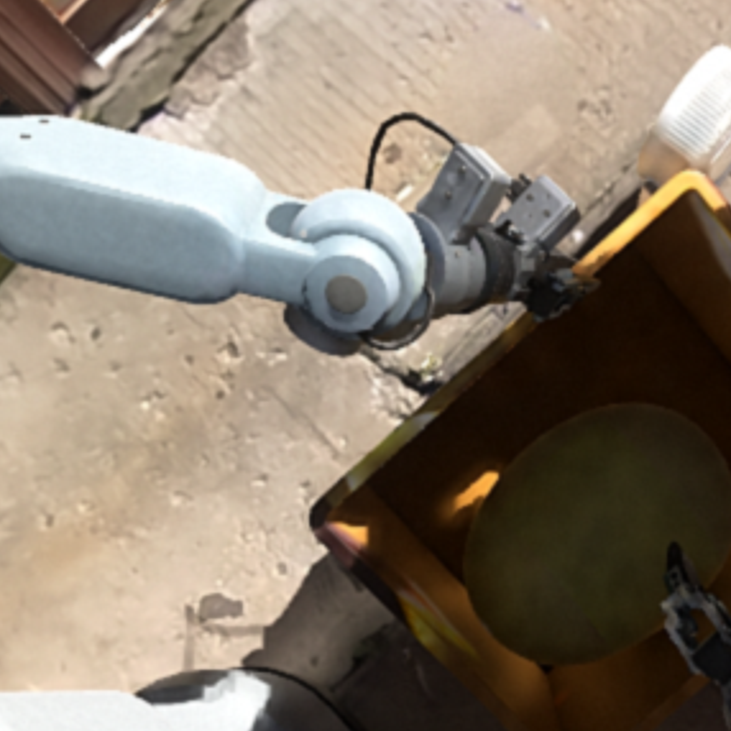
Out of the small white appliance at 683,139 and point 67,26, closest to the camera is the small white appliance at 683,139.
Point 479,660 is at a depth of 930 mm.
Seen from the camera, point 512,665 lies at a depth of 1030 mm.
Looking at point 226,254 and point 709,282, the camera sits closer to point 226,254.
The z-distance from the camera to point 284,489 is 1339 mm.
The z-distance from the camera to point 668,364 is 1130 mm.
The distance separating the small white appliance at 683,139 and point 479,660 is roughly 614 mm.
